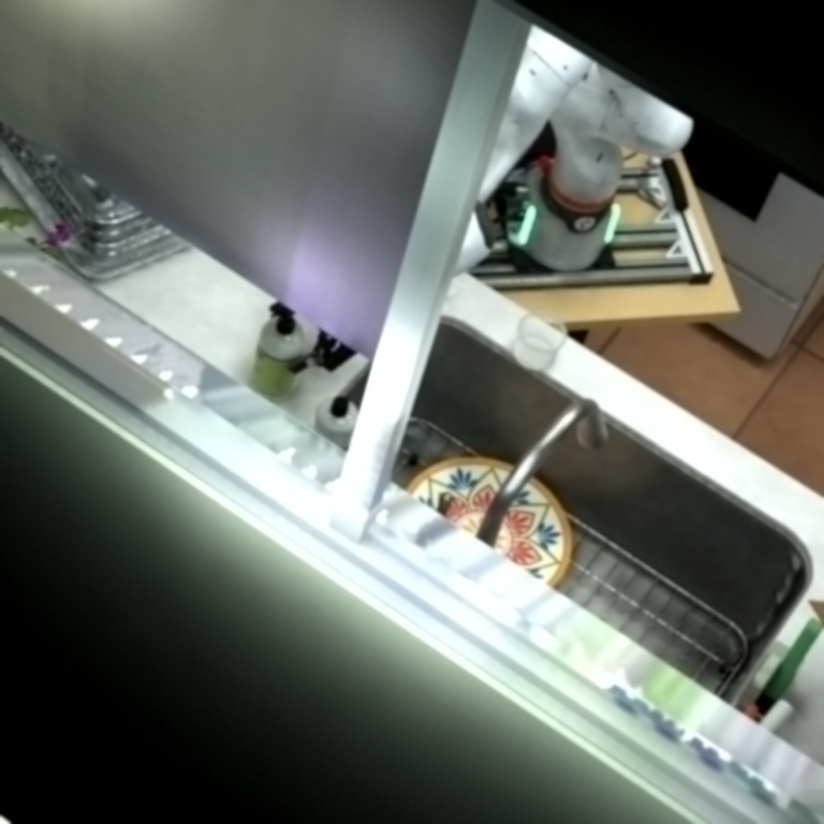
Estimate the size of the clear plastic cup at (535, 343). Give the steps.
True span ≈ 8.8 cm
Edge pixels: (524, 366), (550, 314)
Span in pixels = √((550 - 524)² + (366 - 314)²) = 58 px
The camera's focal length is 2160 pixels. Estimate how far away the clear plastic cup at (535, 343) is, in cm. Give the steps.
Depth = focal length × true span / span in pixels = 2160 × 8.8 / 58 = 327.7 cm
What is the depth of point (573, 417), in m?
2.717
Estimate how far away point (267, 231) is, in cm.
238.2
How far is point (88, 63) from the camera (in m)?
2.372
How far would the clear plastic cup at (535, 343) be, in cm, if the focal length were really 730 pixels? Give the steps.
Depth = focal length × true span / span in pixels = 730 × 8.8 / 58 = 110.8 cm
